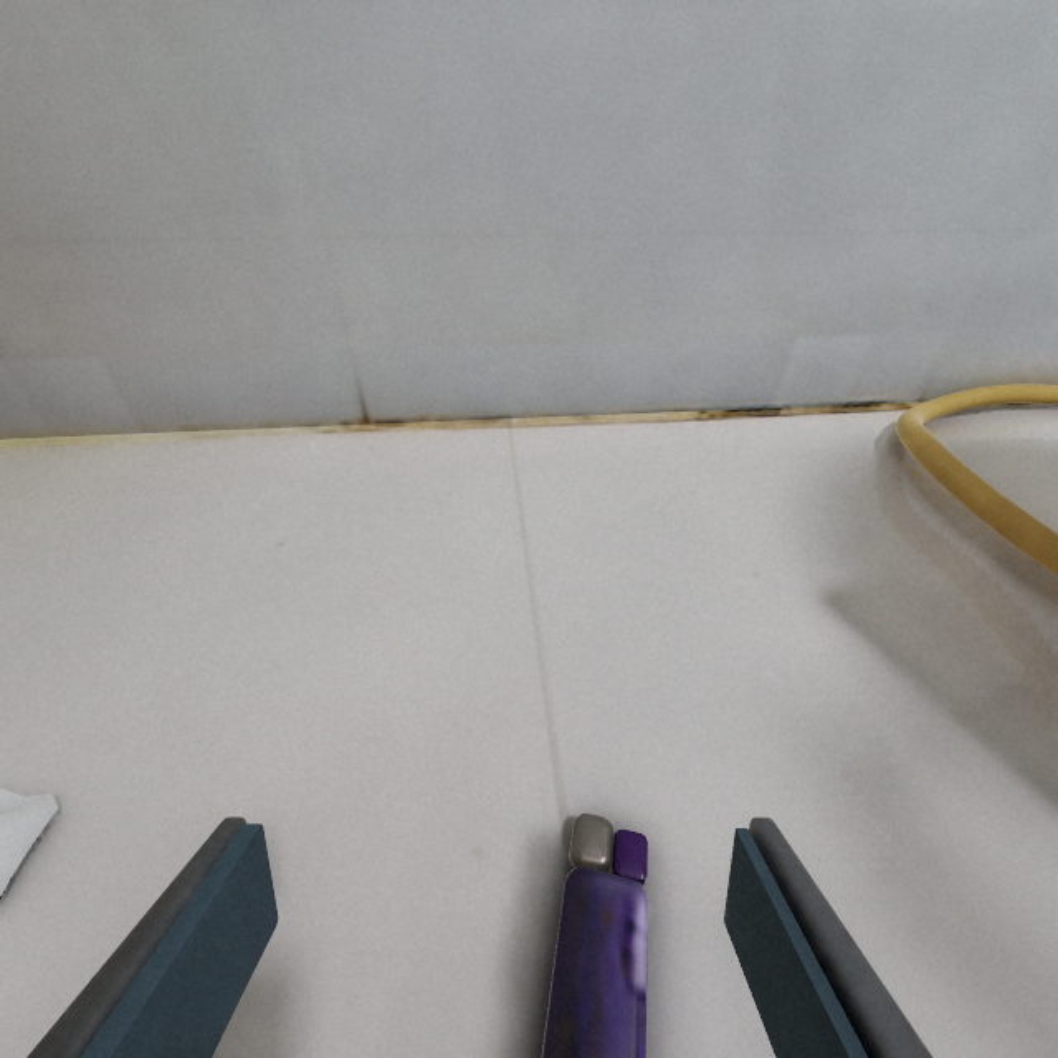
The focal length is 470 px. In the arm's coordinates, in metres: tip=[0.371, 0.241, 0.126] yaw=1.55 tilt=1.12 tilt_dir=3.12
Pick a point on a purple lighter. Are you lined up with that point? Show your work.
Purple lighter: at (589, 938)
Going straight down, the gripper lands at: (509, 953)
Offset right in the picture ≈ 0.021 m
Offset up in the picture ≈ 0.001 m
Picture right, in the arm's axes = (cos(yaw), sin(yaw)) = (cos(1.55), sin(1.55)) = (0.021, 1.000)
Picture up, in the arm's axes = (-sin(yaw), cos(yaw)) = (-1.000, 0.021)
Move = offset right * picture right + offset up * picture up = 0.021 * (0.021, 1.000) + 0.001 * (-1.000, 0.021) = (-0.001, 0.021) m
New position = tip + move = (0.371, 0.241) + (-0.001, 0.021) = (0.370, 0.262) m
Length of the move = sqrt((-0.001)^2 + 0.021^2) = 0.021 m
Lined up (within 0.02 m)? 0.021 >= 0.02, so no
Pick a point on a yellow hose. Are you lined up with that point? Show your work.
Yellow hose: at (964, 483)
Going straight down, the gripper lands at: (509, 953)
Offset right in the picture ≈ 0.246 m
Offset up in the picture ≈ 0.190 m
Picture right, in the arm's axes = (cos(yaw), sin(yaw)) = (cos(1.55), sin(1.55)) = (0.021, 1.000)
Picture up, in the arm's axes = (-sin(yaw), cos(yaw)) = (-1.000, 0.021)
Move = offset right * picture right + offset up * picture up = 0.246 * (0.021, 1.000) + 0.190 * (-1.000, 0.021) = (-0.185, 0.250) m
New position = tip + move = (0.371, 0.241) + (-0.185, 0.250) = (0.186, 0.491) m
Length of the move = sqrt((-0.185)^2 + 0.250^2) = 0.311 m
Lined up (within 0.02 m)? 0.311 >= 0.02, so no
